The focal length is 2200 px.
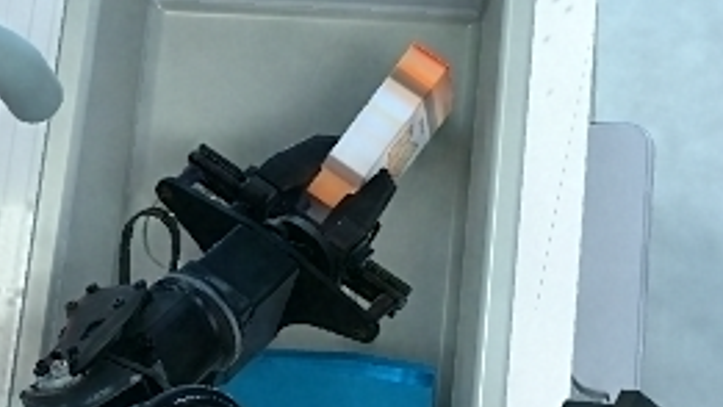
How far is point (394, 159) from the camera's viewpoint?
2.826ft

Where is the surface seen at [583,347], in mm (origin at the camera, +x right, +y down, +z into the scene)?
(95, 62, 946)

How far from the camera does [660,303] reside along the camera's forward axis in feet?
4.704

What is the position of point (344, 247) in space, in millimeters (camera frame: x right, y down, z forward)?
(-6, 16, 813)

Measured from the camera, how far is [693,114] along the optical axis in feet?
4.814

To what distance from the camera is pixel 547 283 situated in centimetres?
82.3

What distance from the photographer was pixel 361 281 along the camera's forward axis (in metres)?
0.821

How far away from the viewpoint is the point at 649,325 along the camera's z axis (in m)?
1.430

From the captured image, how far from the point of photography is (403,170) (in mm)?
884

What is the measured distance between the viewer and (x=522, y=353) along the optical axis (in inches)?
32.13

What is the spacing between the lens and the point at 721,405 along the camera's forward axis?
55.56 inches
